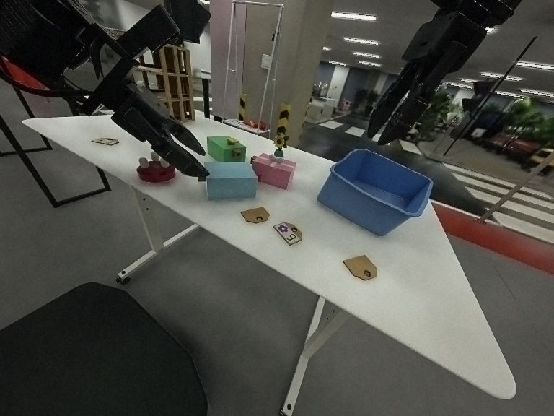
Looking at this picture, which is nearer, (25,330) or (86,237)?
(25,330)

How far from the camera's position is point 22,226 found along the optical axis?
110.2cm

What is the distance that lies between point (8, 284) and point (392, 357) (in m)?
1.923

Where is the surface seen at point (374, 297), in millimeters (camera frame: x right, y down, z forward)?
(145, 135, 264)

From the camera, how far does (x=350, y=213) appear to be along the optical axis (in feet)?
1.276

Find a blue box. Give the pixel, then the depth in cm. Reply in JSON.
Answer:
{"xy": [238, 179], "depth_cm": 37.1}

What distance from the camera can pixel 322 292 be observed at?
0.841 feet

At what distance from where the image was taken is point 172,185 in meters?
0.397

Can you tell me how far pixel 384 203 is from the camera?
31.9 centimetres

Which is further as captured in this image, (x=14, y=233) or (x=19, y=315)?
(x=14, y=233)

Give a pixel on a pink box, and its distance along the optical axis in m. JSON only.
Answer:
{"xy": [285, 178], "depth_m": 0.454}

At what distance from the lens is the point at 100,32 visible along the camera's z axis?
20.8cm

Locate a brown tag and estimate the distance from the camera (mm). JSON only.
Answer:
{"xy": [355, 264], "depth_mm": 305}

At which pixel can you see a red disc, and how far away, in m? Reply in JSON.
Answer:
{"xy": [147, 175], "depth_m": 0.375}

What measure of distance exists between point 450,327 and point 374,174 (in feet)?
1.387

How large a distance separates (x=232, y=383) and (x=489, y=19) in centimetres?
117.8

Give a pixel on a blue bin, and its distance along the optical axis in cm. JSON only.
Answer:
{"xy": [364, 173], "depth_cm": 57.6}

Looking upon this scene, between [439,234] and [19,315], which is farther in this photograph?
[19,315]

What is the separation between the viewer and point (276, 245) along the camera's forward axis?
31.2 cm

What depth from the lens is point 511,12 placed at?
0.227 m

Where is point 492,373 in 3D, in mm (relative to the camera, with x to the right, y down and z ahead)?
(259, 199, 212)

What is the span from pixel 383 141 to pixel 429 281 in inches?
10.23
